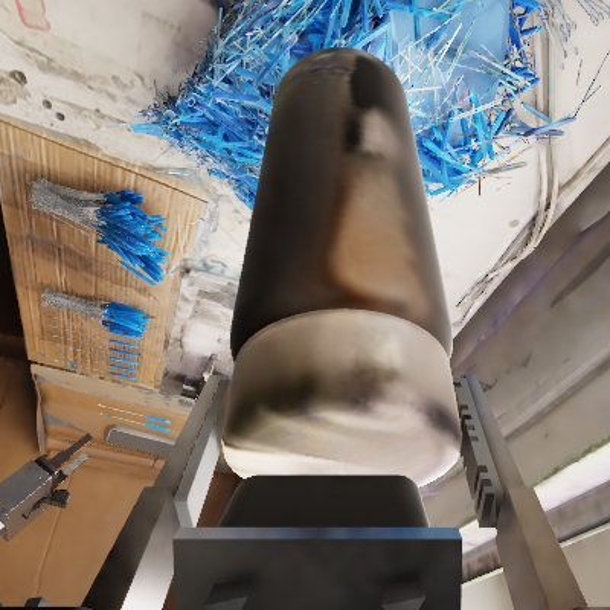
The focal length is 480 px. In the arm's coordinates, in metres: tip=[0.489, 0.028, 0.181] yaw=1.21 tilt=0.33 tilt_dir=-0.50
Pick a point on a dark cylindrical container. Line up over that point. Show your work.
Dark cylindrical container: at (354, 124)
Spot straight below the gripper: (362, 123)
Gap right in the picture ≈ -0.001 m
Gap up in the picture ≈ 0.037 m
Picture right, in the arm's axes = (cos(yaw), sin(yaw)) = (cos(1.21), sin(1.21)) = (0.353, 0.936)
Picture up, in the arm's axes = (-sin(yaw), cos(yaw)) = (-0.936, 0.353)
Move = gap right · picture right + gap up · picture up = -0.001 · (0.353, 0.936) + 0.037 · (-0.936, 0.353) = (-0.035, 0.012) m
Goal = tip + move = (0.489, 0.028) + (-0.035, 0.012) = (0.454, 0.040) m
Length of the move = √((-0.035)² + 0.012²) = 0.037 m
Already lined up (within 0.02 m)? 0.037 ≥ 0.02, so no
